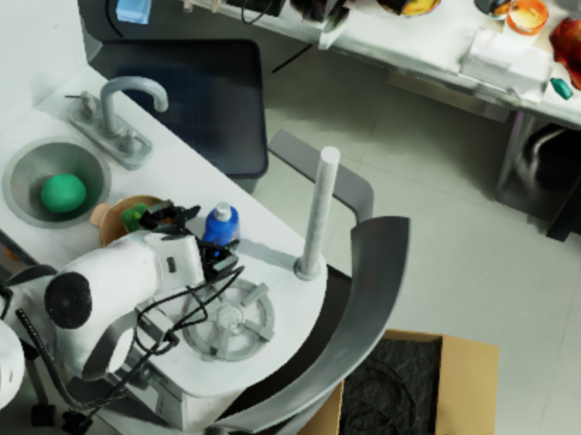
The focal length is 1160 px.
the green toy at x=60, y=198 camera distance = 1.84 m
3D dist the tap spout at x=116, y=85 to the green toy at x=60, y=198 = 0.22 m
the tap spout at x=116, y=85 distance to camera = 1.74 m
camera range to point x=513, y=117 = 3.01 m
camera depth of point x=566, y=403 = 2.69 m
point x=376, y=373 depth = 2.37 m
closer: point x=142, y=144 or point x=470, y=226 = point x=142, y=144
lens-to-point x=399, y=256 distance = 1.95 m
